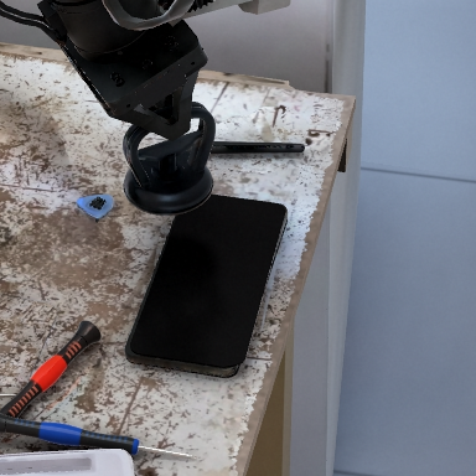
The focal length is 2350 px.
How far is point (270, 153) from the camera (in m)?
1.59
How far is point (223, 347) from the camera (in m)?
1.45
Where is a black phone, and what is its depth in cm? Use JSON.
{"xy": [212, 316], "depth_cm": 146.5}
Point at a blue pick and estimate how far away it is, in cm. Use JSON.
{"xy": [93, 213], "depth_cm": 155.6}
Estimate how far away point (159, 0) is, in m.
1.36
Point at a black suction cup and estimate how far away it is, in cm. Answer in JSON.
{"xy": [149, 186], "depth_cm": 148.7}
